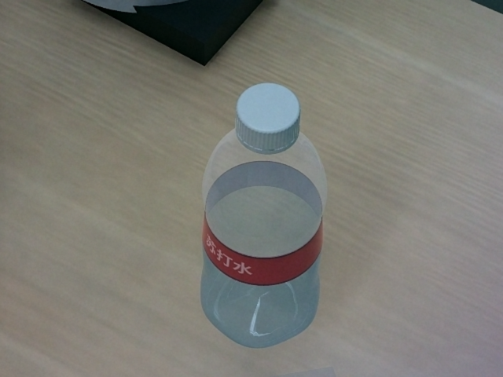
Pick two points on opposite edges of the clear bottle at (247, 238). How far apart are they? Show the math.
Actual span ≈ 6.1 cm
Edge pixels: (202, 236), (323, 242)
Apparent span = √((323 − 202)² + (242 − 236)²) = 121 px
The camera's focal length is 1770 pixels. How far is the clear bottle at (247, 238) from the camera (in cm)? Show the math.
Distance from the camera = focal length × actual span / apparent span = 1770 × 6.1 / 121 = 89.2 cm
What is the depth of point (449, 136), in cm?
102.5
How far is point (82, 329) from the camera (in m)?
0.945
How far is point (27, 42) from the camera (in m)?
1.059
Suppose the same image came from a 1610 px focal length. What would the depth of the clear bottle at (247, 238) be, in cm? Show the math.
Distance from the camera = focal length × actual span / apparent span = 1610 × 6.1 / 121 = 81.2 cm
